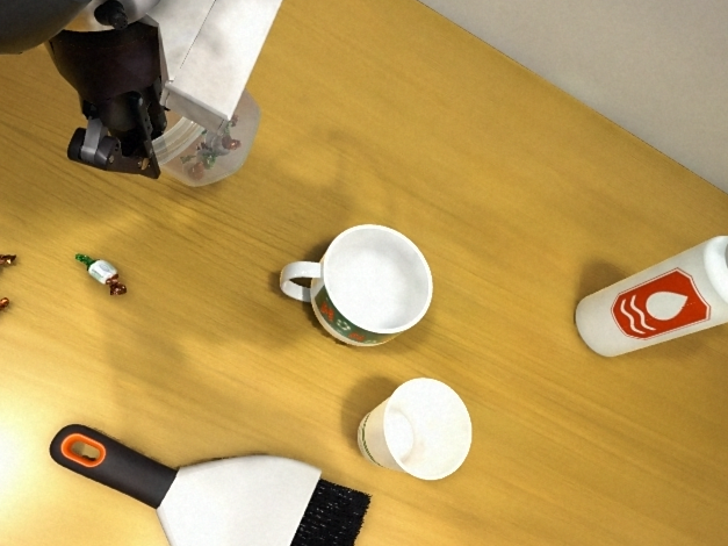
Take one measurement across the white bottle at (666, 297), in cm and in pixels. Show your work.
Actual span: about 8.9 cm
Opposite edges: (652, 266), (684, 335)
Span in the image = sqrt((684 - 652)^2 + (335 - 266)^2) = 76 px
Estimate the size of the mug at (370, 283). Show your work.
Actual span: about 13.1 cm
Opposite edges: (316, 315), (421, 254)
Span in the image = sqrt((421 - 316)^2 + (315 - 254)^2) = 121 px
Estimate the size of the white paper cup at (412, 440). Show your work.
Actual span: about 10.1 cm
Opposite edges: (382, 466), (460, 399)
Span in the image = sqrt((460 - 382)^2 + (466 - 399)^2) = 103 px
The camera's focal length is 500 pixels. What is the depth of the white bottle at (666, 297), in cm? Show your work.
Depth = focal length * actual span / span in the image = 500 * 8.9 / 76 = 58.6 cm
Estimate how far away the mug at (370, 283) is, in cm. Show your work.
Depth = focal length * actual span / span in the image = 500 * 13.1 / 121 = 54.1 cm
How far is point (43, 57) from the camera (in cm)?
56.1
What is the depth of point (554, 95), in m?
0.85
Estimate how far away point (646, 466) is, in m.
0.65
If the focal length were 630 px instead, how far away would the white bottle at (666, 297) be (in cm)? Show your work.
Depth = focal length * actual span / span in the image = 630 * 8.9 / 76 = 73.8 cm
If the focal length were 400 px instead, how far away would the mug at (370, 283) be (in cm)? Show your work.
Depth = focal length * actual span / span in the image = 400 * 13.1 / 121 = 43.3 cm
